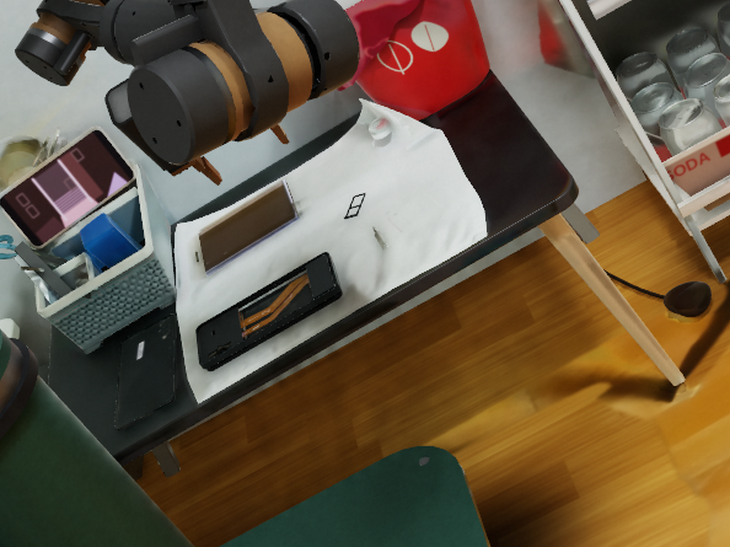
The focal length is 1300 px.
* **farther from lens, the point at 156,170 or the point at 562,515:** point at 156,170
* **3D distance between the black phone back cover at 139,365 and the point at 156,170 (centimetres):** 35
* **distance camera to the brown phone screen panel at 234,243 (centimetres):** 163
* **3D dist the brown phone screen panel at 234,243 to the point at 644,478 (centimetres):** 57
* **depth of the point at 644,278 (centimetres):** 173
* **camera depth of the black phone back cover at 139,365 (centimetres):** 154
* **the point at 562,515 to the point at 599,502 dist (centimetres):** 5
